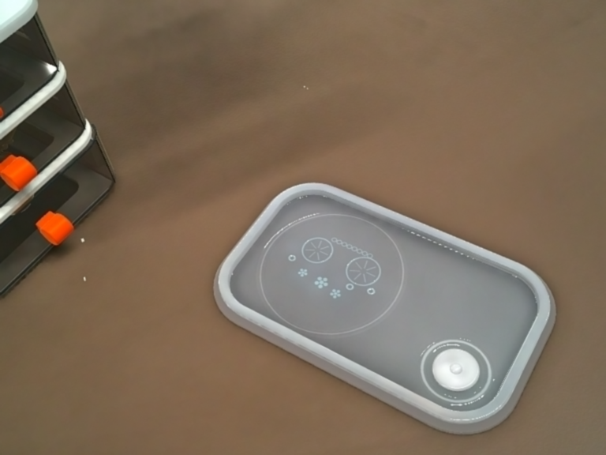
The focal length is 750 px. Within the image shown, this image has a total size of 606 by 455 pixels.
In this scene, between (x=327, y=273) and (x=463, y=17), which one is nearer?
(x=327, y=273)

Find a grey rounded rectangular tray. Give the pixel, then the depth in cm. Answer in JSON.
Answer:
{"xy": [457, 355], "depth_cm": 42.2}

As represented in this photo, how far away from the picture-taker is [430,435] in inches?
15.78

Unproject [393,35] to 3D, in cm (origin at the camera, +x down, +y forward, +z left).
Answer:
(-15.4, 60.1, -7.3)

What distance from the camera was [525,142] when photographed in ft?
1.71

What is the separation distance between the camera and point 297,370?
16.97 inches

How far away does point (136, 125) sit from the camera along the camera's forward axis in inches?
22.24

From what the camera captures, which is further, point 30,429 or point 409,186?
point 409,186

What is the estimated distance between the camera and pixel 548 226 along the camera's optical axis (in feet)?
1.56

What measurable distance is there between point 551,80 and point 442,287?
0.667ft

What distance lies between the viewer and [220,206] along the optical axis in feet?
1.67

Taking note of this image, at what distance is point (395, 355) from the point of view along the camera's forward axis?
1.407 feet

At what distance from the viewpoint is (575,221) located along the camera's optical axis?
18.73 inches

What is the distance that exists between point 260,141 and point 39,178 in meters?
0.16

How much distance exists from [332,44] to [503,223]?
216 millimetres

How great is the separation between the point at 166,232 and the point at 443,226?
183 millimetres

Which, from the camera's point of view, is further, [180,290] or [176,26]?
[176,26]

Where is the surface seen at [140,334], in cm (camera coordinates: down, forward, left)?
(6.5, 45.5, 9.8)
